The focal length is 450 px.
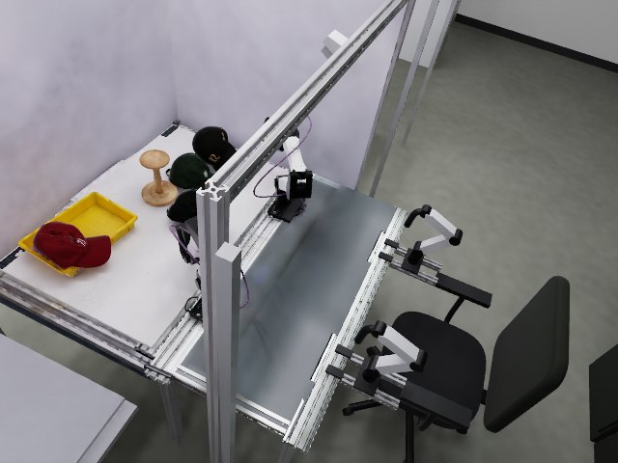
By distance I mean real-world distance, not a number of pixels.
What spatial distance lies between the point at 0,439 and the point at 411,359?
4.070 feet

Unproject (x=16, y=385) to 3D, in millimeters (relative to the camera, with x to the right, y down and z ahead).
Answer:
(-920, 485, 1436)

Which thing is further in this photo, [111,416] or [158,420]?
[158,420]

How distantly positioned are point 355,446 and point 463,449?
55.3cm

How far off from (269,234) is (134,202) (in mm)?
618

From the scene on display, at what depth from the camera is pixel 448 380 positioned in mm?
1948

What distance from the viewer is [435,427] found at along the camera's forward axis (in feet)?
7.505

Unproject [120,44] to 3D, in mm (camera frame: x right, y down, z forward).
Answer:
(-771, -765, 1855)

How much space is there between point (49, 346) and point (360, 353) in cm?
162.0

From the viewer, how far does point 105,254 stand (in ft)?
5.693

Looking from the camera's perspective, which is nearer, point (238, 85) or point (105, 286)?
point (105, 286)

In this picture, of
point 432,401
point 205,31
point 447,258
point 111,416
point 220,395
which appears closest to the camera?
point 220,395

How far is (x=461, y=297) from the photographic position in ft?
6.623

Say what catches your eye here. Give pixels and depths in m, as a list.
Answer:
- red hat (72,243): 1.658 m
- wooden hat stand (152,191): 2.035 m

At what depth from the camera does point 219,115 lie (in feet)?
7.619

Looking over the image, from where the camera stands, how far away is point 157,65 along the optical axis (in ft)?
6.953

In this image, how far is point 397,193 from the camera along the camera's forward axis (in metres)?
3.454

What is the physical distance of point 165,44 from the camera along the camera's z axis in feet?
6.923
